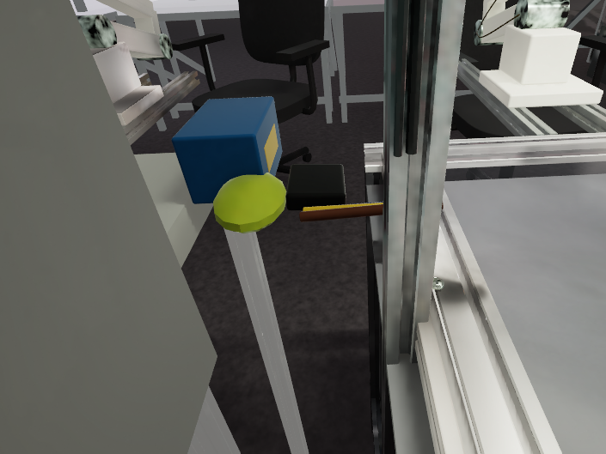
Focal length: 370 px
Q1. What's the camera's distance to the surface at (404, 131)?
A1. ~171 mm

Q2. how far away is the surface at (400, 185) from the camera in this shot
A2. ~188 mm

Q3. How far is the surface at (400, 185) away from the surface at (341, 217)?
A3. ~148 mm

